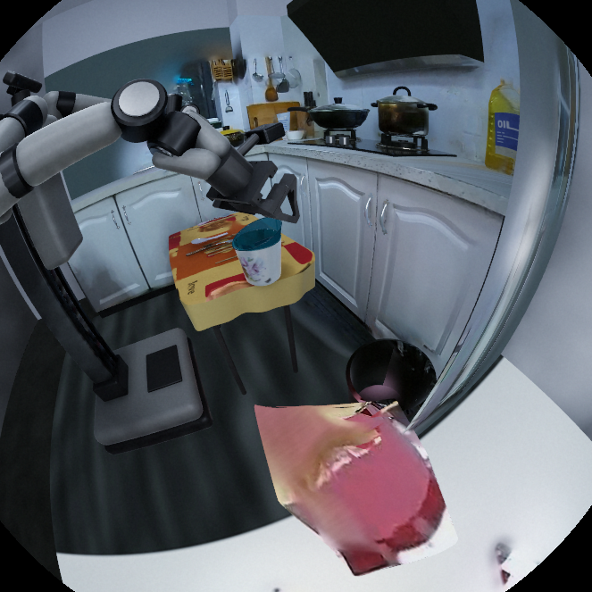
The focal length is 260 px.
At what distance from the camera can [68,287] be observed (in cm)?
58.0

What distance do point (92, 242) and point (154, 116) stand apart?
1.40 meters

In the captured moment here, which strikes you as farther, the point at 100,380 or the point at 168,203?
the point at 168,203

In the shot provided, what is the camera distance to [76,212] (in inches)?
39.07

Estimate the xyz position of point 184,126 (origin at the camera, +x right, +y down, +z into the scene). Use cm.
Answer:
(-12.6, -19.3, 22.6)

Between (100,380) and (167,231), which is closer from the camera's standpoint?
(100,380)

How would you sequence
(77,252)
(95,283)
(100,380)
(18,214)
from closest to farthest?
(18,214) < (100,380) < (77,252) < (95,283)

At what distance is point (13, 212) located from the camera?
0.34 m

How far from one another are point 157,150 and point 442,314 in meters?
0.76

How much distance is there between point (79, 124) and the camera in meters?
0.15

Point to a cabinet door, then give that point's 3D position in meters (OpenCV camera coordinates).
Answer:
(103, 252), at (-1.138, -0.254, 1.190)

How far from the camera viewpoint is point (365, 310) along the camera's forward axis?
1.04m

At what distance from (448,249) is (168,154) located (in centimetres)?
63.4

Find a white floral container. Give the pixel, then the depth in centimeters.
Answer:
[257,261], 57.4 centimeters

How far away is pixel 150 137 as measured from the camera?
221 mm

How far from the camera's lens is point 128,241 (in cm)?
123.8

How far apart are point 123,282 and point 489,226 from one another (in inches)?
69.59

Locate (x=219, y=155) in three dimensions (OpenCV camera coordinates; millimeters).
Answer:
(-91, -166, 262)

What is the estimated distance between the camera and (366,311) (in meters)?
1.04
